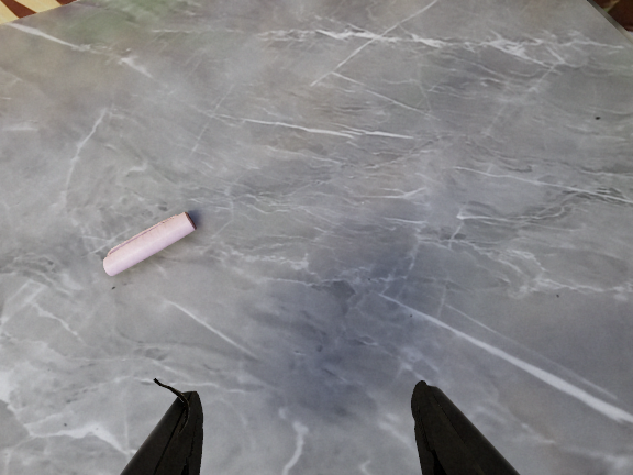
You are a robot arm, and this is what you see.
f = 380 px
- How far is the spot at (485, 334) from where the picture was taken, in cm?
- The depth is 20.3 cm.
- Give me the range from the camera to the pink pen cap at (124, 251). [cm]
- 22.3 cm.
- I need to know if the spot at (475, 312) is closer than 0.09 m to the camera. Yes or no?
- No.
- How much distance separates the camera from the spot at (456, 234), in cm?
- About 22.8 cm.
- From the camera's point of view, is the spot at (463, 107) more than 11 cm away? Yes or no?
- Yes.
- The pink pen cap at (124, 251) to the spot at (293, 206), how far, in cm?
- ~10.9 cm
